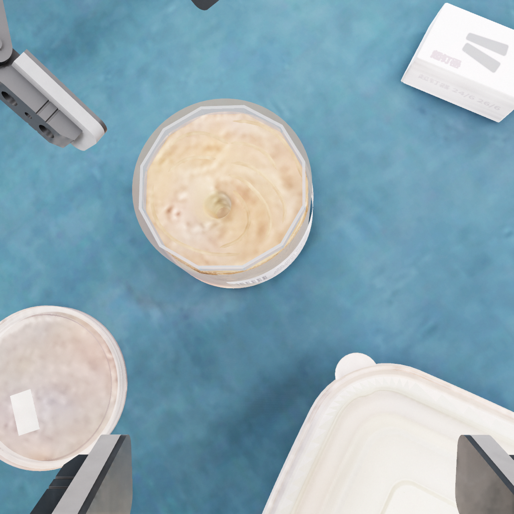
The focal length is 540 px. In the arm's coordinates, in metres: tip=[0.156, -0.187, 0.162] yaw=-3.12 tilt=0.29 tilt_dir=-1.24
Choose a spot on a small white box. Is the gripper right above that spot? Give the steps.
Small white box: pixel (443, 60)
Where the gripper would land: (299, 397)
Error right in the image: about 0.076 m
Error up in the image: about 0.171 m
Image right, in the arm's axes = (cos(yaw), sin(yaw)) = (cos(-3.12), sin(-3.12)) = (-1.000, -0.022)
Image up, in the arm's axes = (-sin(yaw), cos(yaw)) = (0.022, -1.000)
Move = error right * image right + error up * image up = 0.076 * (-1.000, -0.022) + 0.171 * (0.022, -1.000) = (-0.072, -0.173) m
Target = tip + move = (0.156, -0.187) + (-0.072, -0.173) = (0.084, -0.360) m
Distance to move = sqrt((-0.072)^2 + (-0.173)^2) = 0.187 m
Lined up (within 0.02 m)? 0.187 >= 0.02, so no
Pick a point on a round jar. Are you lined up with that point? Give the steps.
Round jar: pixel (158, 141)
Where the gripper would land: (299, 397)
Error right in the image: about -0.063 m
Error up in the image: about 0.123 m
Image right, in the arm's axes = (cos(yaw), sin(yaw)) = (cos(-3.12), sin(-3.12)) = (-1.000, -0.022)
Image up, in the arm's axes = (-sin(yaw), cos(yaw)) = (0.022, -1.000)
Move = error right * image right + error up * image up = -0.063 * (-1.000, -0.022) + 0.123 * (0.022, -1.000) = (0.066, -0.122) m
Target = tip + move = (0.156, -0.187) + (0.066, -0.122) = (0.222, -0.309) m
Distance to move = sqrt(0.066^2 + (-0.122)^2) = 0.139 m
Lined up (within 0.02 m)? 0.139 >= 0.02, so no
